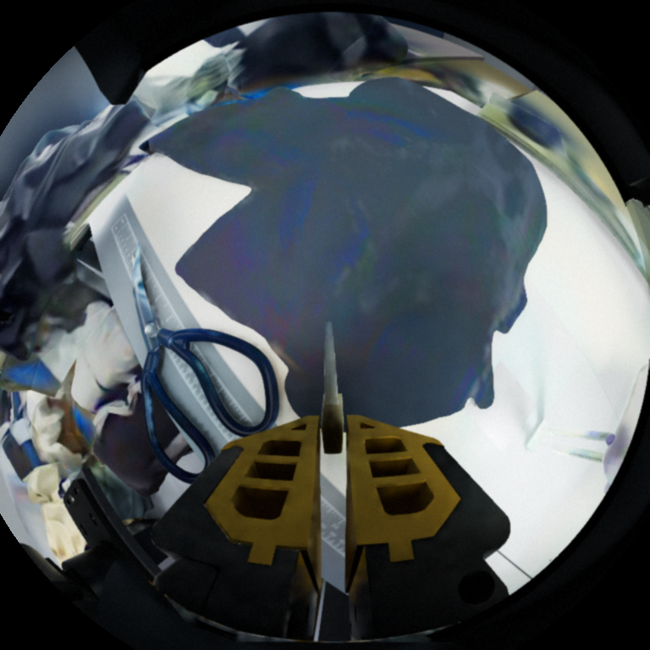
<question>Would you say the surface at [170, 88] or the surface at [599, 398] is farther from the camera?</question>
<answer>surface at [170, 88]</answer>
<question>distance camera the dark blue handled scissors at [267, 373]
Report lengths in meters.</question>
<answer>0.160</answer>
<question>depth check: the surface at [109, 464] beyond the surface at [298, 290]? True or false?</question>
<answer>true</answer>
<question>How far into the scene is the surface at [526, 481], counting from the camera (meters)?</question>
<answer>0.134</answer>
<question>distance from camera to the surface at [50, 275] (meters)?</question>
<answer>0.225</answer>
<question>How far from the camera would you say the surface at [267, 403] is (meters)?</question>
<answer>0.157</answer>
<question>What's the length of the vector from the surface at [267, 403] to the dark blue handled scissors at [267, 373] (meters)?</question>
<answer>0.019</answer>
